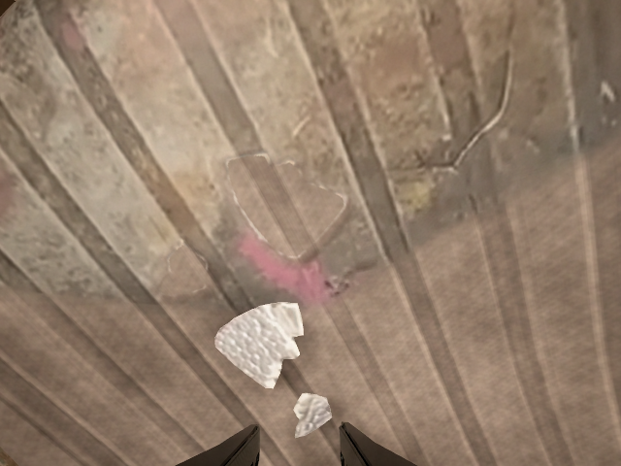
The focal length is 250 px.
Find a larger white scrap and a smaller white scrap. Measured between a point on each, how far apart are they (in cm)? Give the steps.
Larger white scrap: pixel (264, 354), depth ≈ 12.7 cm
Smaller white scrap: pixel (309, 407), depth ≈ 13.1 cm
Difference across the image ≈ 3.7 cm
Depth difference = 13.1 − 12.7 = 0.4 cm
Straight-line distance = √(difference across the image² + depth difference²) = √(3.7² + 0.4²) = 3.7 cm
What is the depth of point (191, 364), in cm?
14.9
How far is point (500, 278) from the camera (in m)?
0.13
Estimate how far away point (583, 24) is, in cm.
9.0
